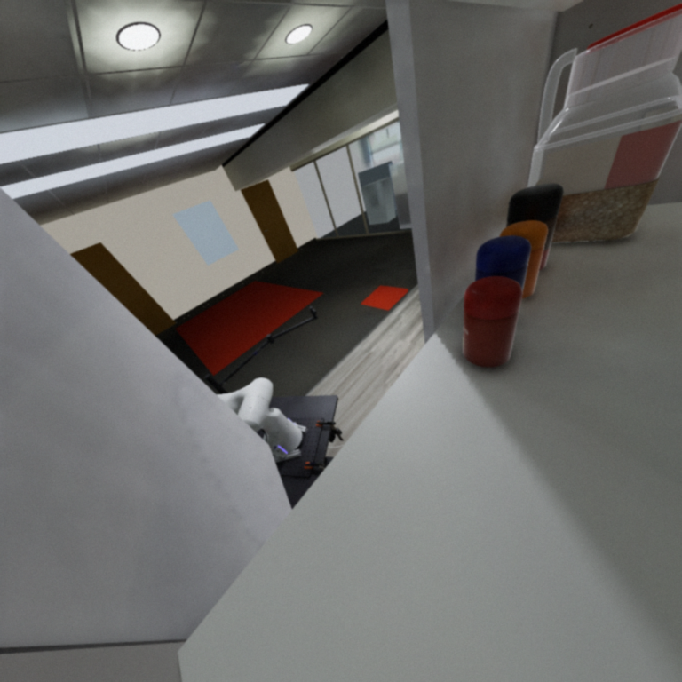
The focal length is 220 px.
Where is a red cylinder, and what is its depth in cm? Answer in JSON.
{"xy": [492, 295], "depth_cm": 18.3}
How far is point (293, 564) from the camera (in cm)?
15.9
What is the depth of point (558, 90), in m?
0.353
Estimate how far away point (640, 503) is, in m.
0.131
